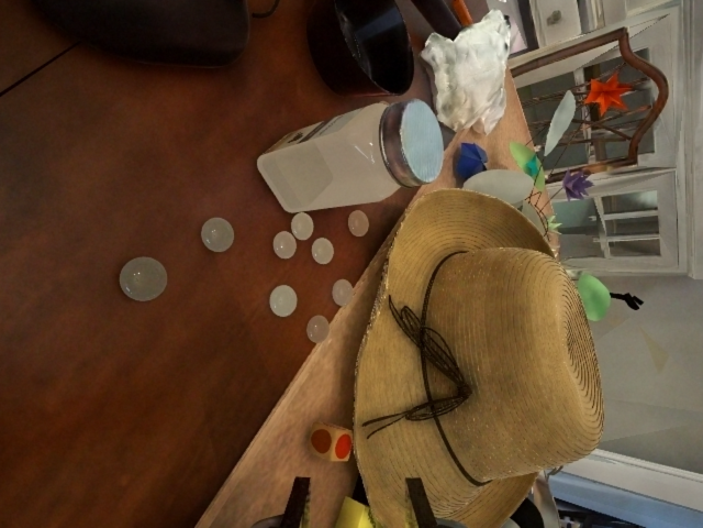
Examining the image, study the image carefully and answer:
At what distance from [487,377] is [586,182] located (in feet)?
1.361

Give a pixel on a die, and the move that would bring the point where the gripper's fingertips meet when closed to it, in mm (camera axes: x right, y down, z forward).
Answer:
[331,441], offset (-16, 14, 82)

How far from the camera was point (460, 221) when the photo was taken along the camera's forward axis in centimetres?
38.4

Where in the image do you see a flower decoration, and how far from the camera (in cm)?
(479,182), 43.0 cm

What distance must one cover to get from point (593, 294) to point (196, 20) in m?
0.477

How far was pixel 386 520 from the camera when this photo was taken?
0.943 ft

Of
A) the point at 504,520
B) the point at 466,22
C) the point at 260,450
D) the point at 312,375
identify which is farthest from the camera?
the point at 466,22

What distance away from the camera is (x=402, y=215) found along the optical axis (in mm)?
371

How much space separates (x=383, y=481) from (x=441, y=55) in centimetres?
39.7

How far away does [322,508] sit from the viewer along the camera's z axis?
0.922 feet

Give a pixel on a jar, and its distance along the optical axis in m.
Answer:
[330, 179], 0.217 m

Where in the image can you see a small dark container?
[367,51]

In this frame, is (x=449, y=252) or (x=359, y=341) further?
(x=449, y=252)

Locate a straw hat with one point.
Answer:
(457, 325)

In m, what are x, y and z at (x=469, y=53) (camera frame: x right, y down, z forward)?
(0.124, -0.220, 0.403)

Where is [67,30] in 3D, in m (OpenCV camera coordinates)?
(-0.122, -0.100, 0.168)

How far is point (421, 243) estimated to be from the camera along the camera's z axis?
357 mm

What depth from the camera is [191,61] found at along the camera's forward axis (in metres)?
0.204

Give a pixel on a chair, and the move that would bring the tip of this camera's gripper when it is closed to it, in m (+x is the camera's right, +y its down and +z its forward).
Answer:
(620, 34), offset (0.696, -0.699, 0.822)

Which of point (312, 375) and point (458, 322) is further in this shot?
point (458, 322)

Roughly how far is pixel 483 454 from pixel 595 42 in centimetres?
117.9

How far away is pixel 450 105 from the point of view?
425 mm

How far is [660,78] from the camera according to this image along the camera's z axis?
100.4cm
